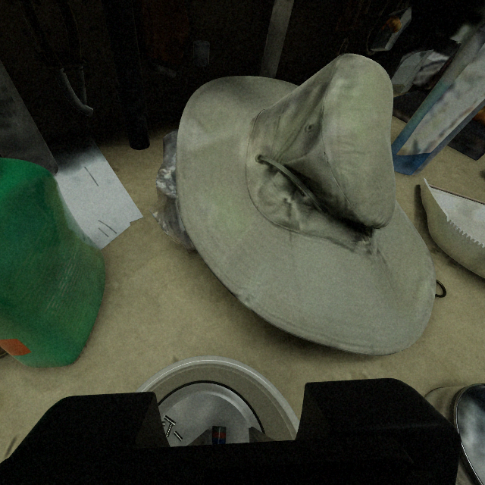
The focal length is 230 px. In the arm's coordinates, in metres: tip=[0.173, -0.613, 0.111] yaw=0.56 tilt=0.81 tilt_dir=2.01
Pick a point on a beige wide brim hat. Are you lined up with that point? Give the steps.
Beige wide brim hat: at (262, 181)
Going straight down, the gripper lands at: (221, 430)
Error right in the image ≈ 0.049 m
Error up in the image ≈ 0.204 m
Image right, in the arm's axes = (cos(yaw), sin(yaw)) = (cos(0.56), sin(0.56)) = (0.847, 0.531)
Image up, in the arm's axes = (-sin(yaw), cos(yaw)) = (-0.531, 0.847)
Move = error right × image right + error up × image up = 0.049 × (0.847, 0.531) + 0.204 × (-0.531, 0.847) = (-0.067, 0.199) m
New position = tip + move = (0.173, -0.613) + (-0.067, 0.199) = (0.106, -0.414) m
Distance to move = √((-0.067)² + 0.199²) = 0.210 m
Lined up (within 0.02 m)? 0.210 ≥ 0.02, so no
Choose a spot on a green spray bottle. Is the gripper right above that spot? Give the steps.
Green spray bottle: at (23, 239)
Going straight down, the gripper lands at: (221, 430)
Error right in the image ≈ -0.115 m
Error up in the image ≈ 0.092 m
Image right, in the arm's axes = (cos(yaw), sin(yaw)) = (cos(0.56), sin(0.56)) = (0.847, 0.531)
Image up, in the arm's axes = (-sin(yaw), cos(yaw)) = (-0.531, 0.847)
Move = error right × image right + error up × image up = -0.115 × (0.847, 0.531) + 0.092 × (-0.531, 0.847) = (-0.146, 0.017) m
New position = tip + move = (0.173, -0.613) + (-0.146, 0.017) = (0.027, -0.596) m
Distance to move = √((-0.146)² + 0.017²) = 0.147 m
Lined up (within 0.02 m)? 0.147 ≥ 0.02, so no
